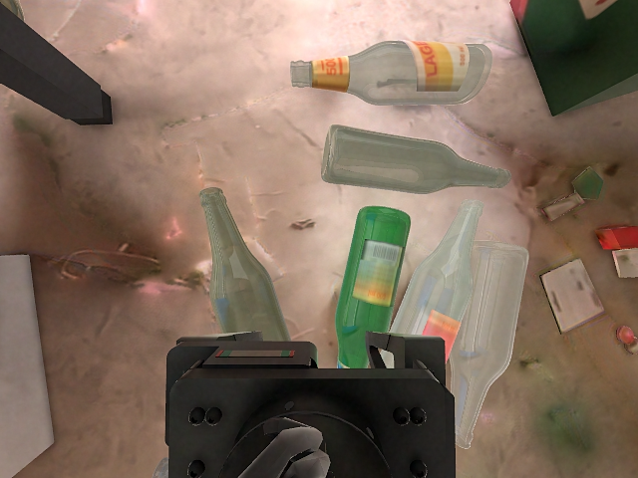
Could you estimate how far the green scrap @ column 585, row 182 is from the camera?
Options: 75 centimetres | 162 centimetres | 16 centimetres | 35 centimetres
35 centimetres
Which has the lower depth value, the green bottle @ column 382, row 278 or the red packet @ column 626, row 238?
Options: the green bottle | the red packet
the green bottle
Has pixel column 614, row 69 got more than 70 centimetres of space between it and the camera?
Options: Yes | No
No
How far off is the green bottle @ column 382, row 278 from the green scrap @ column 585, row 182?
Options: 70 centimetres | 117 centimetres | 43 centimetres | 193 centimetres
43 centimetres
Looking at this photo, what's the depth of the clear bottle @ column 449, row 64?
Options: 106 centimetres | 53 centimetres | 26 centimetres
26 centimetres
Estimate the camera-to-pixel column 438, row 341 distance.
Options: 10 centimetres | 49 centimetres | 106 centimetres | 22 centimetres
10 centimetres
